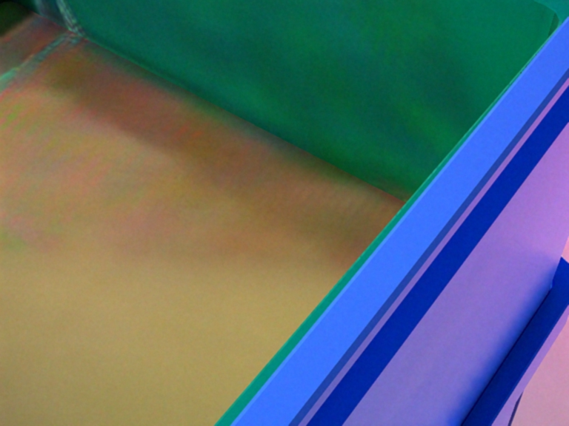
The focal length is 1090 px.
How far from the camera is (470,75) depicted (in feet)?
2.412

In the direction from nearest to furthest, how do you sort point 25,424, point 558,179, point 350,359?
point 350,359 → point 558,179 → point 25,424

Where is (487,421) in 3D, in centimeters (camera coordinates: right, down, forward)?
(14.3, 14.7, 77.0)

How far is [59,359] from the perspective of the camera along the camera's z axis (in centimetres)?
74.6

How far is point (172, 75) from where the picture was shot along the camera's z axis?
931mm

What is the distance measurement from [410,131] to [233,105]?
17.3 cm

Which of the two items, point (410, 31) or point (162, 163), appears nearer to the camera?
point (410, 31)

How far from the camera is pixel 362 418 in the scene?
0.489m

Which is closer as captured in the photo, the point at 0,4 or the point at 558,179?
the point at 558,179

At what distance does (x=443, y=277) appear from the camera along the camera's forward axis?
1.480 feet

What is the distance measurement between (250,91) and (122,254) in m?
0.175

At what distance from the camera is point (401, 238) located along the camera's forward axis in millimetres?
406

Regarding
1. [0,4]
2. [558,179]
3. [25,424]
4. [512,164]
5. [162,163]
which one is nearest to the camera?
[512,164]

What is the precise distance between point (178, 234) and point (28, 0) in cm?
30.8

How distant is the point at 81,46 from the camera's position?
966 mm

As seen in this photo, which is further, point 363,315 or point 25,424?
point 25,424

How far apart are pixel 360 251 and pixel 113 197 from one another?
195 mm

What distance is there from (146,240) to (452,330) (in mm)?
312

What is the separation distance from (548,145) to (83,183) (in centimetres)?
44.9

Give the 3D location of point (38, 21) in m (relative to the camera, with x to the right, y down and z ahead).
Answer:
(-0.222, -0.174, 0.988)

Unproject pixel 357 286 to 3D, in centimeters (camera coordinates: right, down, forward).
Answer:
(2.6, 2.6, 39.0)

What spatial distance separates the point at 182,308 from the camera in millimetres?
778

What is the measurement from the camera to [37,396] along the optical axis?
2.382 ft
